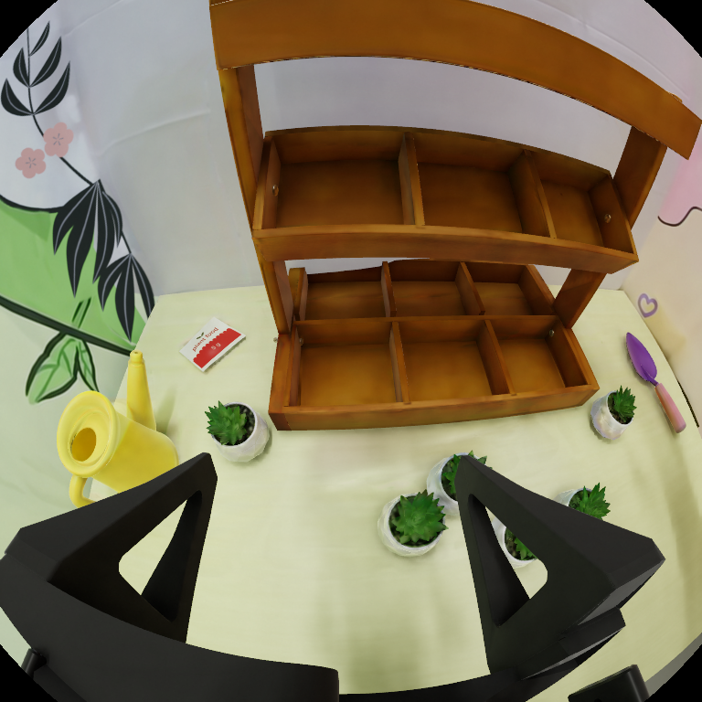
Along the tool axis, the succulent @ <617, 417> sits beyond the tool tip by 15.9 cm.
Measured along the approach axis, the fingertips are short of the yellow watering can @ <90, 452> by 11.2 cm.
To point straight at the spot at pixel <526, 74>, the robot's hand shifts in its camera picture up.
The horizontal offset in the image from the tool tip to the succulent @ <617, 417> is 36.1 cm to the right.
